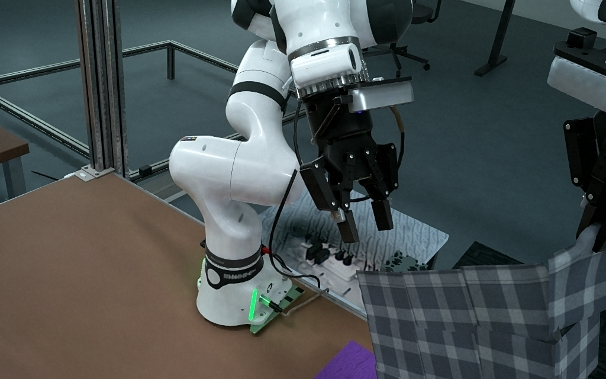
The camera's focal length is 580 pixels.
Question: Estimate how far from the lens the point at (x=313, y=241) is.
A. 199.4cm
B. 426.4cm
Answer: A

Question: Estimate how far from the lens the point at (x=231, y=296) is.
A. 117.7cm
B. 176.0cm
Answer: A

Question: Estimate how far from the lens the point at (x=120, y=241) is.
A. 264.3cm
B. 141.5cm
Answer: B

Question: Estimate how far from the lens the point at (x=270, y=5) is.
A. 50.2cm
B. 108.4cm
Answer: B

